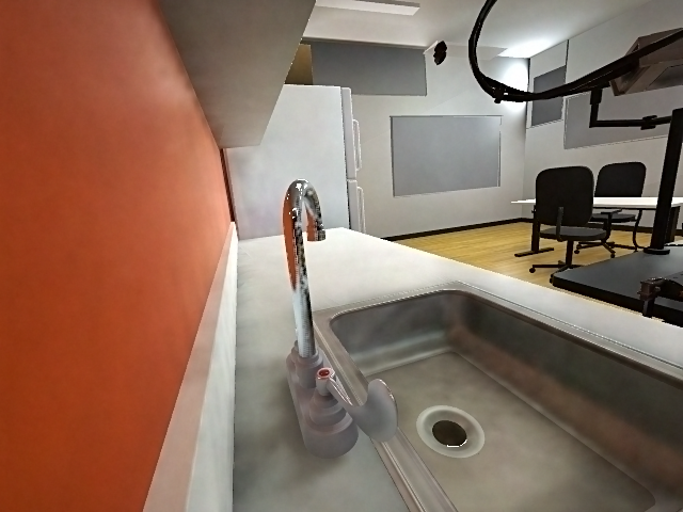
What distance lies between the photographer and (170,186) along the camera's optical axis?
0.880 feet

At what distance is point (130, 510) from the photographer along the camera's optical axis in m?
0.113

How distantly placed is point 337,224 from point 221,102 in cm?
109.5

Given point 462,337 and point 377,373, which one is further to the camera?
point 462,337

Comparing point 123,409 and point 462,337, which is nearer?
point 123,409

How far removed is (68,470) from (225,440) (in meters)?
0.178

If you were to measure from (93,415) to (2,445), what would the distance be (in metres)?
0.038

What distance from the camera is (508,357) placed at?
0.513m

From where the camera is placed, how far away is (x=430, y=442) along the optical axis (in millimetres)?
393

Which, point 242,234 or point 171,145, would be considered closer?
point 171,145

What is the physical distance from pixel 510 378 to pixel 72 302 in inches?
22.70

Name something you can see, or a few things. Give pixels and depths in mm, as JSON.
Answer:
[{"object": "faucet handle", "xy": [372, 413], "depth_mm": 194}, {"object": "faucet spout", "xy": [299, 288], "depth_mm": 287}]

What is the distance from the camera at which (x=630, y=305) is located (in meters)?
0.544

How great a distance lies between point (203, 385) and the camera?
202 mm

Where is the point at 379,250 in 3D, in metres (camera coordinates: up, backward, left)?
(0.021, -1.056, -0.138)

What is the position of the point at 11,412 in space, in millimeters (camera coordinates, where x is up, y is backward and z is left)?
(-37, -68, 78)

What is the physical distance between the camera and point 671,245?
2.494 ft

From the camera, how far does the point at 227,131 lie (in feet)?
3.582
